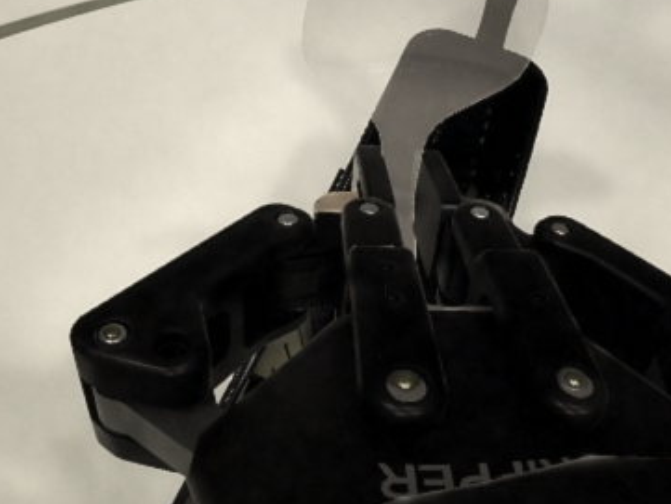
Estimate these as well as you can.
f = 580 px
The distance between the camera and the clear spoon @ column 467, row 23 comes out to 134 mm.
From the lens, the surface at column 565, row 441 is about 77 mm away.
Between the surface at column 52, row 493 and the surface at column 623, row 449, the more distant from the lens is the surface at column 52, row 493.
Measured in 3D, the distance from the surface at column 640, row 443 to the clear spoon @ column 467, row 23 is 104 mm.
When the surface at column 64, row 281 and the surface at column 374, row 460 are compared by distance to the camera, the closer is the surface at column 374, row 460.
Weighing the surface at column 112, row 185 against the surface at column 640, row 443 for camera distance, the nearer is the surface at column 640, row 443.
